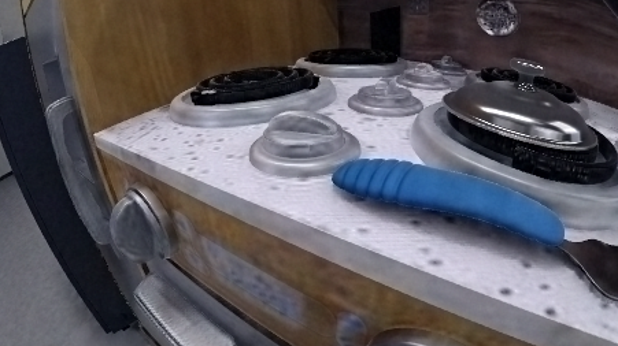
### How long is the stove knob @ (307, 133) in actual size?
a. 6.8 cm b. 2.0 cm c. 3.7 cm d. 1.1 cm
c.

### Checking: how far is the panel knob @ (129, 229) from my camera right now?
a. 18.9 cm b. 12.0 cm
a.

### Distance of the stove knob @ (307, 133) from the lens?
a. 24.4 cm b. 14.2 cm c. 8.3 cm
b.

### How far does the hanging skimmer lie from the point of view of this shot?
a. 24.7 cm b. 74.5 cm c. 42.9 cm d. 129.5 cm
a.

